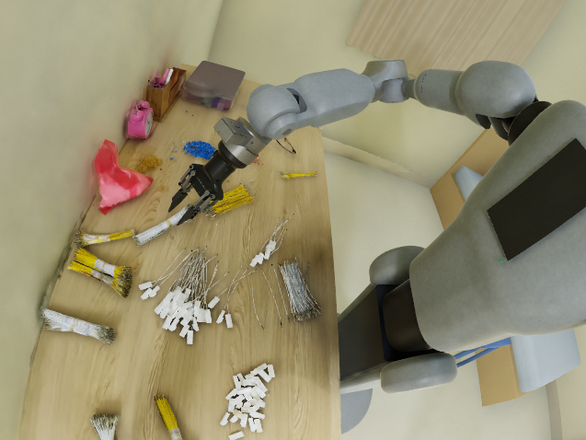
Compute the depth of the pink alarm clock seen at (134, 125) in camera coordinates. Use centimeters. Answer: 64.7 cm
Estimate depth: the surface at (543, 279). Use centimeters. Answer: 21.4 cm
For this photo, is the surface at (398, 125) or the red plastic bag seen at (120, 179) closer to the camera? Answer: The red plastic bag seen at (120, 179)
